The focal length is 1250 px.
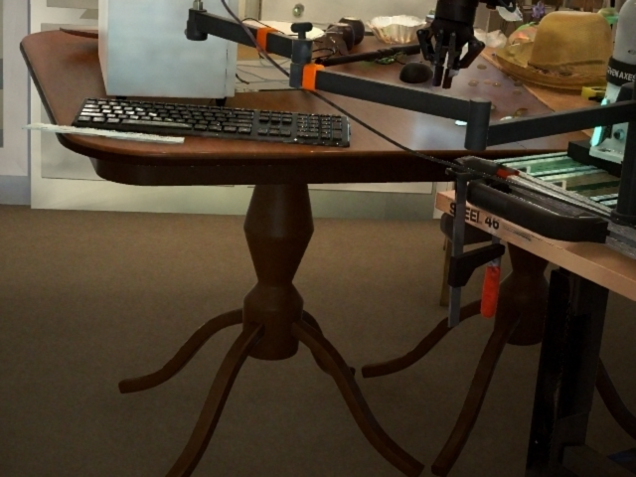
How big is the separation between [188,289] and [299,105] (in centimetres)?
131.3

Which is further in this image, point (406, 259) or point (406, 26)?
point (406, 259)

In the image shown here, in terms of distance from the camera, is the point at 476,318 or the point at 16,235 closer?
the point at 476,318

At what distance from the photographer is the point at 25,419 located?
271.5 cm

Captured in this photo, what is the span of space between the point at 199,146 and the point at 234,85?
0.266 meters

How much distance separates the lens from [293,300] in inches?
102.29

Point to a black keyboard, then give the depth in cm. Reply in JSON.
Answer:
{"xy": [166, 119], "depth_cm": 205.0}

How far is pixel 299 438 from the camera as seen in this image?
107.46 inches

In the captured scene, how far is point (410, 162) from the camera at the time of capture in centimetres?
204.5

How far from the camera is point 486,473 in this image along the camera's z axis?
264.8 cm

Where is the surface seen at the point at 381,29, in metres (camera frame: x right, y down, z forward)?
(0.146, -0.485, 2.898)

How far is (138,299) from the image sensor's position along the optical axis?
11.152 ft

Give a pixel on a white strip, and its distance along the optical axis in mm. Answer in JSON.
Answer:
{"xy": [63, 130], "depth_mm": 1980}

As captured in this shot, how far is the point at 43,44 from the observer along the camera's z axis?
263.3 cm

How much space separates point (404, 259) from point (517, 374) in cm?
81.1

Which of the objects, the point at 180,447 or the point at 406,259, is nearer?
the point at 180,447

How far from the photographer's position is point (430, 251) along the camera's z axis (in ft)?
12.950

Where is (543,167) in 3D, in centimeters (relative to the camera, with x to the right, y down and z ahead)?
(34.3, -10.8, 190.8)

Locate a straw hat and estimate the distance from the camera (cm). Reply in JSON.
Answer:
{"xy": [558, 38], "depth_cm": 260.8}

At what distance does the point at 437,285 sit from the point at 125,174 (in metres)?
1.765
